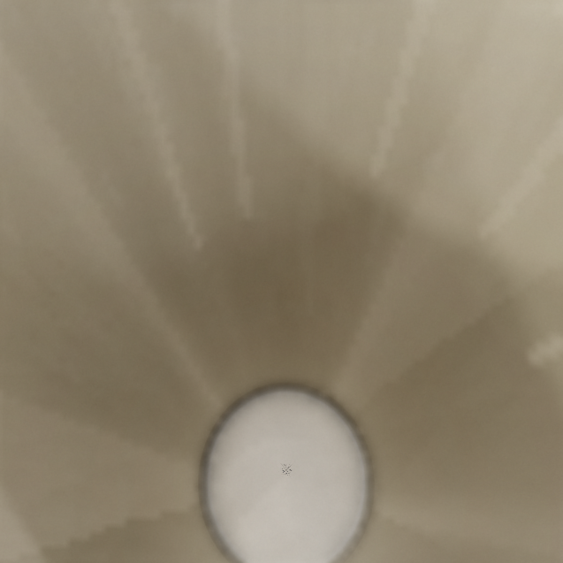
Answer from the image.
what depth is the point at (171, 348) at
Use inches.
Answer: Around 3.0 in.
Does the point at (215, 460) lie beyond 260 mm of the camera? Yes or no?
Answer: no
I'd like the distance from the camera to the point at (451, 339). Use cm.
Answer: Maybe 6.4 cm.
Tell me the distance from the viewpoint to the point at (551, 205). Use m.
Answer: Maybe 0.040 m.
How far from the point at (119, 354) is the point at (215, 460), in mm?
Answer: That's roughly 76 mm.
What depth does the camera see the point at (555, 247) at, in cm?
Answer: That's 4.2 cm.
